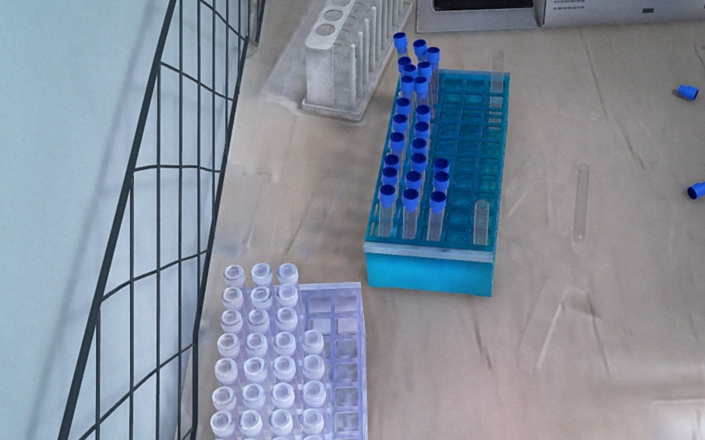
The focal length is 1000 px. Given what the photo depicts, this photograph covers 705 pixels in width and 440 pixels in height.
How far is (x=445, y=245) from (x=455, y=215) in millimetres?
108

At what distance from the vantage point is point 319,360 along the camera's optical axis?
739mm

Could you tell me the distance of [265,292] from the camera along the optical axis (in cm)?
78.9

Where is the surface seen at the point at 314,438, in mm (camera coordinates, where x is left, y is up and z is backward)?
(26, -152, -695)

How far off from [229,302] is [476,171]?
28.1 centimetres

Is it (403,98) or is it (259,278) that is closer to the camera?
(259,278)

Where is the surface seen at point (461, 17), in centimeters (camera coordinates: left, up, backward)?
(-13.0, 24.0, -118.9)

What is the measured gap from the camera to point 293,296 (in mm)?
782

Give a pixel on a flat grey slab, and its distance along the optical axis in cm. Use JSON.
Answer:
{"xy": [451, 17], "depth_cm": 119.0}

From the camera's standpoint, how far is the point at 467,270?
2.907 feet

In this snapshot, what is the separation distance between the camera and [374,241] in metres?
0.880

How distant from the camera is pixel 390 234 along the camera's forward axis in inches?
34.82

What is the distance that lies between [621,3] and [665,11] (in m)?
0.054

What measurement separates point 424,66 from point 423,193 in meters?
0.134

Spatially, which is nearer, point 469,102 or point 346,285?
point 346,285

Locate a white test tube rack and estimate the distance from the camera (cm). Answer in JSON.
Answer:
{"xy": [327, 93], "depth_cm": 107.3}

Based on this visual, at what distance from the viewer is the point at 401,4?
1183 mm

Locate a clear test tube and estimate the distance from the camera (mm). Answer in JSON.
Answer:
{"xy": [495, 86], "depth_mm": 1003}

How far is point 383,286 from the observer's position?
3.023 ft
